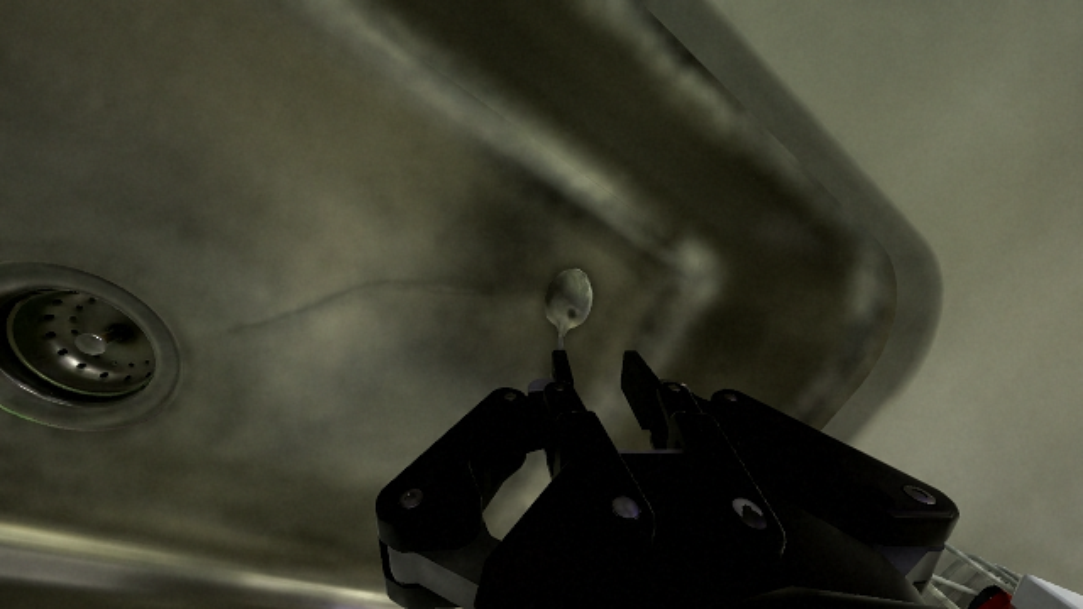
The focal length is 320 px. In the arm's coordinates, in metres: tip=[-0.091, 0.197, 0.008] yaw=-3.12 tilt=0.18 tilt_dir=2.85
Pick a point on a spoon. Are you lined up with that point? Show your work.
Spoon: at (574, 298)
Spot straight below the gripper: (556, 310)
Error right in the picture ~ 0.013 m
Error up in the picture ~ 0.010 m
Picture right, in the arm's axes = (cos(yaw), sin(yaw)) = (cos(-3.12), sin(-3.12)) = (-1.000, -0.022)
Picture up, in the arm's axes = (-sin(yaw), cos(yaw)) = (0.022, -1.000)
Move = error right * picture right + error up * picture up = 0.013 * (-1.000, -0.022) + 0.010 * (0.022, -1.000) = (-0.013, -0.010) m
Goal = tip + move = (-0.091, 0.197) + (-0.013, -0.010) = (-0.104, 0.187) m
Distance to move = sqrt((-0.013)**2 + (-0.010)**2) = 0.016 m
Lined up (within 0.02 m)? 0.016 < 0.02, so yes
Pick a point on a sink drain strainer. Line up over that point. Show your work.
Sink drain strainer: at (41, 357)
Spot straight below the gripper: (556, 310)
Error right in the picture ~ -0.352 m
Error up in the picture ~ -0.030 m
Picture right, in the arm's axes = (cos(yaw), sin(yaw)) = (cos(-3.12), sin(-3.12)) = (-1.000, -0.022)
Picture up, in the arm's axes = (-sin(yaw), cos(yaw)) = (0.022, -1.000)
Move = error right * picture right + error up * picture up = -0.352 * (-1.000, -0.022) + (-0.030) * (0.022, -1.000) = (0.351, 0.038) m
Goal = tip + move = (-0.091, 0.197) + (0.351, 0.038) = (0.260, 0.235) m
Distance to move = sqrt(0.351**2 + 0.038**2) = 0.353 m
Lined up already (within 0.02 m)? 0.353 >= 0.02, so no
